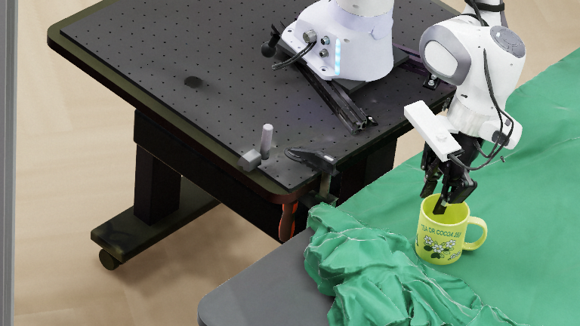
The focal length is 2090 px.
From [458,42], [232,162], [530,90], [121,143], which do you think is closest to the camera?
[458,42]

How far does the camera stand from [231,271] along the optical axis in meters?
4.682

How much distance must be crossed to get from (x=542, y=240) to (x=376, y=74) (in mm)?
470

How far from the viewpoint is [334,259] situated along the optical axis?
3547mm

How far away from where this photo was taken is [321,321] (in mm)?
3525

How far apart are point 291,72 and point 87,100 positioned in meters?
1.215

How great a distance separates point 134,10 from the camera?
13.451ft

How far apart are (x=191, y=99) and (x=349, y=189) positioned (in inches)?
15.27

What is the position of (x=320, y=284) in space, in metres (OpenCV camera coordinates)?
(0.052, 0.209, 3.577)

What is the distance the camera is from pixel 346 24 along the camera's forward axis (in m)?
3.882

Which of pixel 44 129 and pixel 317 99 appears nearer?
pixel 317 99

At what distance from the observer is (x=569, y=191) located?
3842 millimetres

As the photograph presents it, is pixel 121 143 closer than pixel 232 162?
No

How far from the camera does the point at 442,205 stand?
3.620 metres

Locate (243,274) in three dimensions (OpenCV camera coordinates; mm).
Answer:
(-80, 192, 3598)

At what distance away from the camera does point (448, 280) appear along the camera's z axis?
3619 mm

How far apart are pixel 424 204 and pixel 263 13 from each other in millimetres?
674

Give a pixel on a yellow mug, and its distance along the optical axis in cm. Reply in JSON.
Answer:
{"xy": [433, 247], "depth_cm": 363.4}
